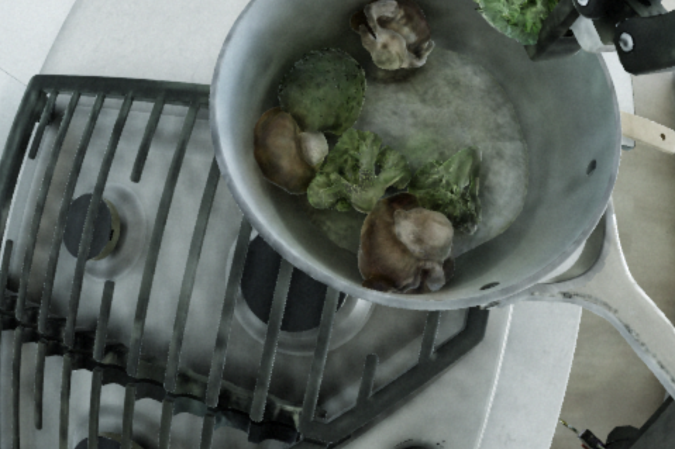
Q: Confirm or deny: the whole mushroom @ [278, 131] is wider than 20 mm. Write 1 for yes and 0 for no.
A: 1
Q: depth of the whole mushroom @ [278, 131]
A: The estimated depth of the whole mushroom @ [278, 131] from the camera is 224 mm.
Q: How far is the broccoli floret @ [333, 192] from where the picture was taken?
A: The camera sees the broccoli floret @ [333, 192] at a depth of 224 mm.
